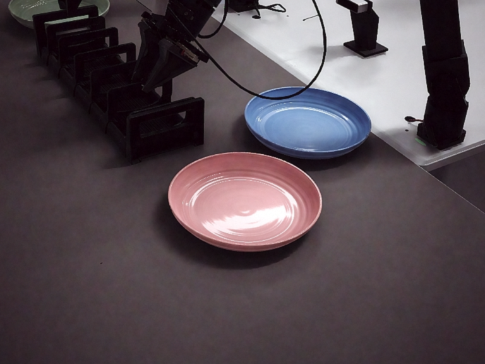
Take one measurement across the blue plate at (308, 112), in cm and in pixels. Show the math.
Actual span ≈ 19.7 cm
Edge pixels: (245, 123), (371, 123)
Span in the image = 371 - 245 = 126 px
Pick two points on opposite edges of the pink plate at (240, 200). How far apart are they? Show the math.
Actual span ≈ 19.9 cm
Edge pixels: (168, 202), (321, 202)
Span in the image = 321 - 168 = 153 px
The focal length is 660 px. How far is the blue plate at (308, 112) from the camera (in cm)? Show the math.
Distance = focal length × actual span / span in the image = 660 × 19.7 / 126 = 103.2 cm
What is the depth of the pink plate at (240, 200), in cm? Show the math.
Distance = focal length × actual span / span in the image = 660 × 19.9 / 153 = 85.8 cm
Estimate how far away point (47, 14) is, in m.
1.167
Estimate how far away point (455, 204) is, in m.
0.914
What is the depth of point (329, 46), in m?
1.303
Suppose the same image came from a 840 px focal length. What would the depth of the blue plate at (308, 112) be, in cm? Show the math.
Distance = focal length × actual span / span in the image = 840 × 19.7 / 126 = 131.3 cm
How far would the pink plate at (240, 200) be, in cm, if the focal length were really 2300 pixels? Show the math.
Distance = focal length × actual span / span in the image = 2300 × 19.9 / 153 = 299.2 cm
